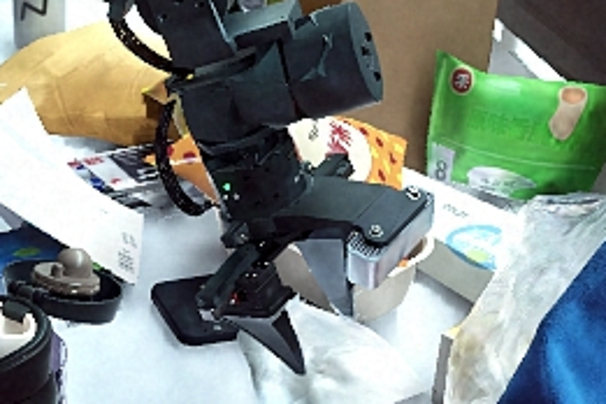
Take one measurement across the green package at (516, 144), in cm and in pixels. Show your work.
Real span ≈ 10.9 cm
Opposite edges: (505, 197), (530, 78)
Span in pixels = sqrt((530 - 505)^2 + (197 - 78)^2) = 122 px
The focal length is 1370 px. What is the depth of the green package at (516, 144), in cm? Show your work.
Distance from the camera = focal length * real span / span in pixels = 1370 * 10.9 / 122 = 122.4 cm
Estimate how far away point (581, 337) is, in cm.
75.8
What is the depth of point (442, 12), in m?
1.165
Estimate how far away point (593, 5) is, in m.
1.343
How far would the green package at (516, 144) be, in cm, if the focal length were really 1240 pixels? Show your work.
Distance from the camera = focal length * real span / span in pixels = 1240 * 10.9 / 122 = 110.8 cm
